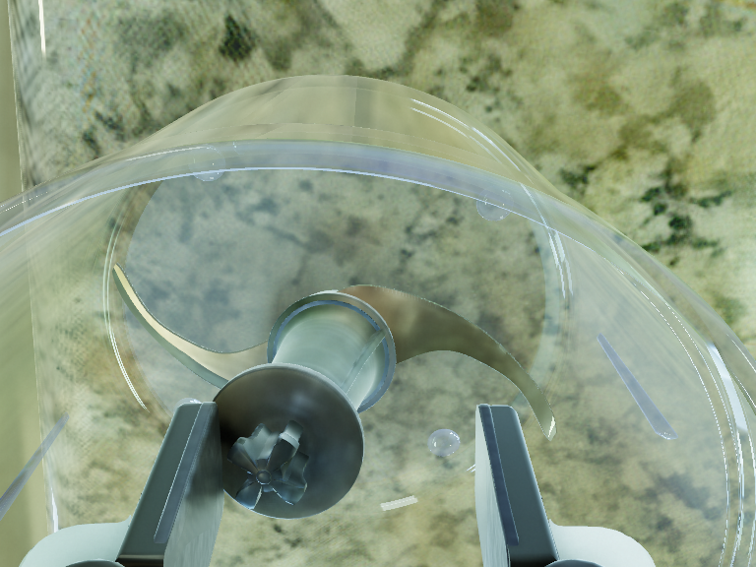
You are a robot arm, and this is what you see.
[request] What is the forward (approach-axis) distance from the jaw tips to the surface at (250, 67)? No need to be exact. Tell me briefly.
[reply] Around 7 cm forward.
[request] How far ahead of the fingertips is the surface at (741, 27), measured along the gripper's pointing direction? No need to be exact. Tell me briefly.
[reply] It's 7 cm.
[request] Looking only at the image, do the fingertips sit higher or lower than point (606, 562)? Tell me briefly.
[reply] The fingertips are higher in the image.
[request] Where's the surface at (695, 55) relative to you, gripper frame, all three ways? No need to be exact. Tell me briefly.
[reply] Roughly 8 cm to the right, 5 cm up and 7 cm forward.
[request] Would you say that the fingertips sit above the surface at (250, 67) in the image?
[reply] No.
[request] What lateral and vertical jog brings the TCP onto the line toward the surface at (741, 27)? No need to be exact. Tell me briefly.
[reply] Shift 9 cm to the right and 6 cm up.
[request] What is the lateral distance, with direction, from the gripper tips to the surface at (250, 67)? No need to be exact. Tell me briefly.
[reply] Best guess: 2 cm to the left.
